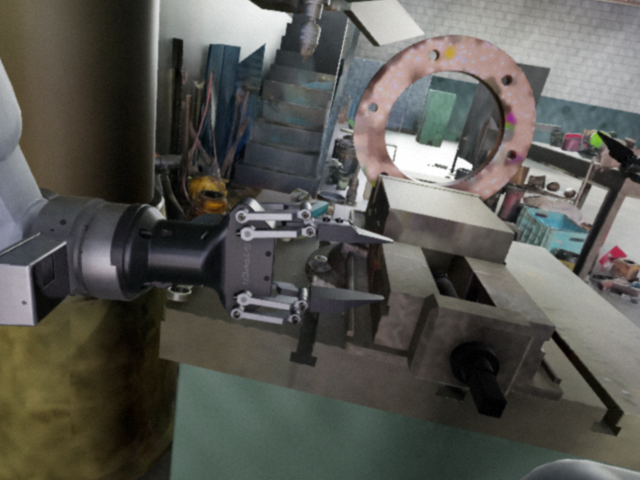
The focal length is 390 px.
* **lens-to-steel drill chuck @ x=307, y=46 distance:** 105.8 cm.
* **the surface at x=148, y=352 depth value:** 79.6 cm.
* **direct distance the steel drill chuck @ x=307, y=46–the pinkish flange ring @ x=399, y=70:** 59.7 cm.
* **lens-to-pinkish flange ring @ x=399, y=70 distance:** 56.3 cm.
* **range to the surface at x=368, y=245:** 57.9 cm.
